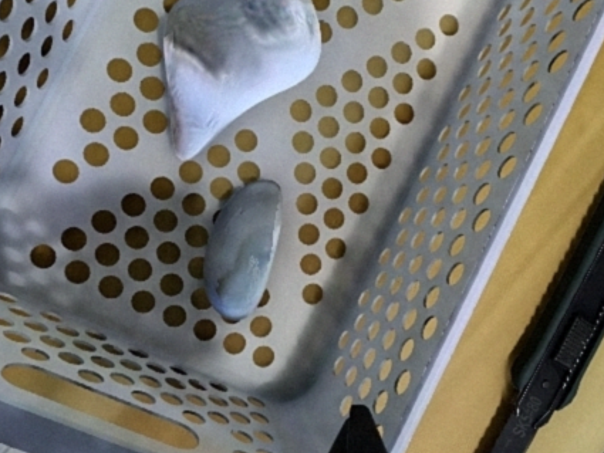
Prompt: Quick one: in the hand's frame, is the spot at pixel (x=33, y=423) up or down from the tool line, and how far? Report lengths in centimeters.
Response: Down 2.8 centimeters.

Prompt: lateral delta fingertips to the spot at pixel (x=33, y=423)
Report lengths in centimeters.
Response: Left 8.9 centimeters.

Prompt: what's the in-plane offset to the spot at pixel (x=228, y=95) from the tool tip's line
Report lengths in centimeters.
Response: Left 5.1 centimeters / up 3.5 centimeters.

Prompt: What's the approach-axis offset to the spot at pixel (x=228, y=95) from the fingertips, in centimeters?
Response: 14.0 centimeters.

